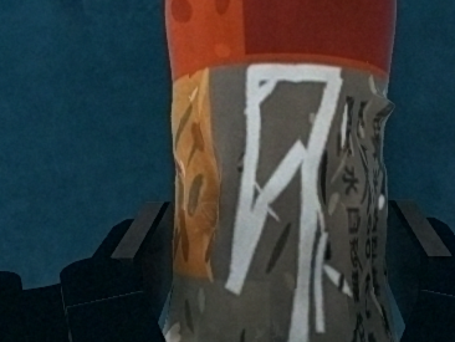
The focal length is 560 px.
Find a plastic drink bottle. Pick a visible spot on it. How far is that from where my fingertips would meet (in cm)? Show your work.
Where the fingertips would meet: at (279, 237), depth ≈ 15.3 cm
Plastic drink bottle: at (264, 277), depth ≈ 11.5 cm
Forward = object depth - fingertip depth = 11.5 - 15.3 = -3.8 cm
Right of the fingertips ≈ -0.4 cm
Down from the fingertips ≈ 0.2 cm
Total distance = √(forward² + right² + down²) = √((-3.8)² + (-0.4)² + 0.2²) = 3.8 cm
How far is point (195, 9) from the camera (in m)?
0.127
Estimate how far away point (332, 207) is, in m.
0.121
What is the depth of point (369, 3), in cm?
12.7
